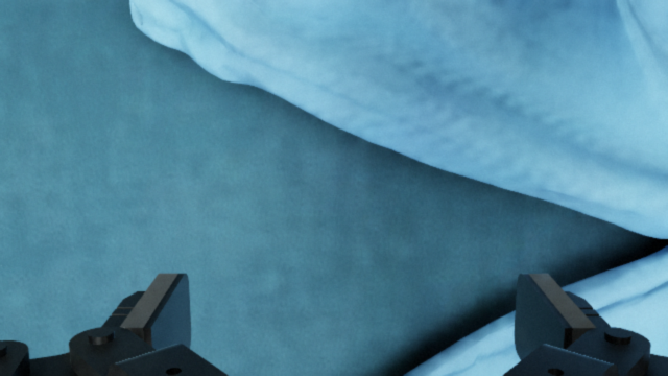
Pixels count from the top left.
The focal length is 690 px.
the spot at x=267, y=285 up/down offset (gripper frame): 4.2 cm down
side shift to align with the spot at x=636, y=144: 11.5 cm to the right
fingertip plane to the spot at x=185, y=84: 12.7 cm
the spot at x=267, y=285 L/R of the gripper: left
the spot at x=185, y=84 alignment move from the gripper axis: 6.9 cm to the left, 4.9 cm up
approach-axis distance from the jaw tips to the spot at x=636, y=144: 9.7 cm
